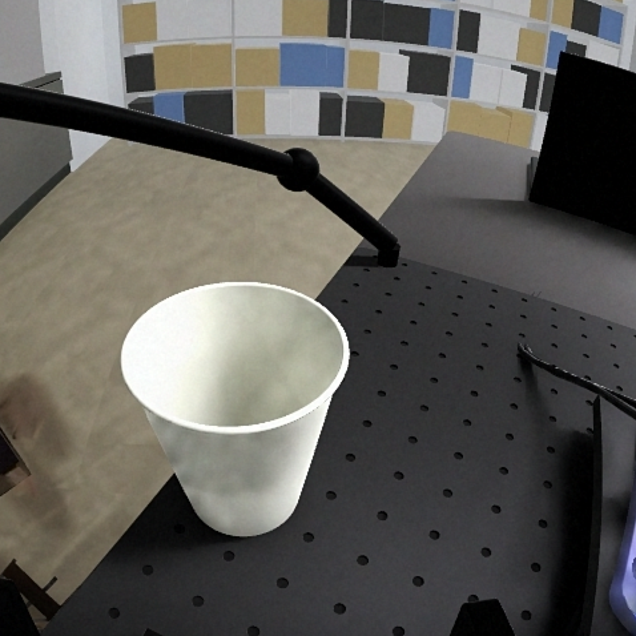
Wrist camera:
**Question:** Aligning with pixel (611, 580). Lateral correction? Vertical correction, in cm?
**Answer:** Right 16.2 cm; down 8.2 cm

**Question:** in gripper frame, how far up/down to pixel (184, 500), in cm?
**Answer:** Down 8.4 cm

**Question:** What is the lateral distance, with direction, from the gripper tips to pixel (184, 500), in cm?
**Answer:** Left 4.3 cm

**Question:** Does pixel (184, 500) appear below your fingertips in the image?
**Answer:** No

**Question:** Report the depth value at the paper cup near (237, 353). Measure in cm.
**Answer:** 23.4 cm

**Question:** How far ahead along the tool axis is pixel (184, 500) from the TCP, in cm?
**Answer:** 13.1 cm

